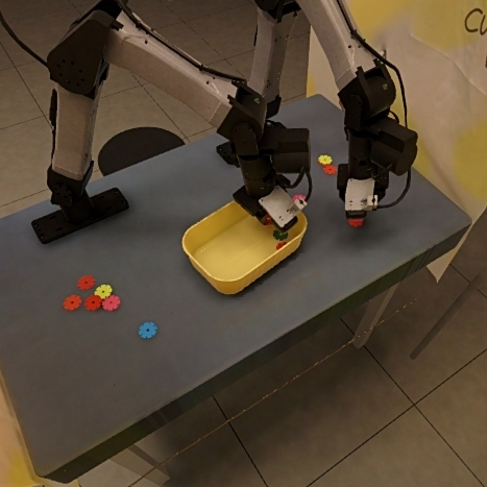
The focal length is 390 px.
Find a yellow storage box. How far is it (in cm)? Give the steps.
Location: (247, 243)
Opposite edges: (224, 206), (269, 269)
Apparent span = sqrt((269 - 224)^2 + (269 - 206)^2) = 77 px
True span ≈ 16.5 cm
Depth = focal length * true span / apparent span = 390 * 16.5 / 77 = 83.6 cm
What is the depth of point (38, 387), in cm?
67.3
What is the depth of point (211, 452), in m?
1.332
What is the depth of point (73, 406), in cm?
65.8
